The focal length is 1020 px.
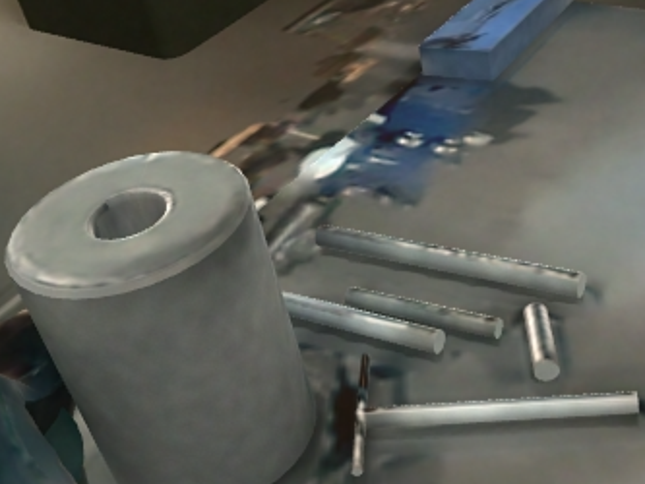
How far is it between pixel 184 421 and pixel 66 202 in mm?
178

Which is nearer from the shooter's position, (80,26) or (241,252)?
(241,252)

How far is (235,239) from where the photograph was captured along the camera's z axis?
2.230ft

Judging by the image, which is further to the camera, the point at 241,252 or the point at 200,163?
the point at 200,163

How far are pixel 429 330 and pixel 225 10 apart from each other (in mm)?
795

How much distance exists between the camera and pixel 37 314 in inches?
27.09

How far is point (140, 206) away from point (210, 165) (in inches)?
2.24

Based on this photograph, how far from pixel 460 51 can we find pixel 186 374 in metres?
0.648

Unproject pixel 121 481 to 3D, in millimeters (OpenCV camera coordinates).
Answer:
(-152, 181, 783)

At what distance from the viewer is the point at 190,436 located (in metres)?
0.721

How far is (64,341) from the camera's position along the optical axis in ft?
2.253

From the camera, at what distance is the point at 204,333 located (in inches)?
26.86

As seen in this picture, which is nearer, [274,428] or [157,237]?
[157,237]

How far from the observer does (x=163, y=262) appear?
0.659 metres

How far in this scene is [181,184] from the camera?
73.5 cm

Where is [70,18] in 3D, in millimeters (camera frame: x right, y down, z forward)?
(-363, -323, 1544)

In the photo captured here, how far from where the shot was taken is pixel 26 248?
707mm
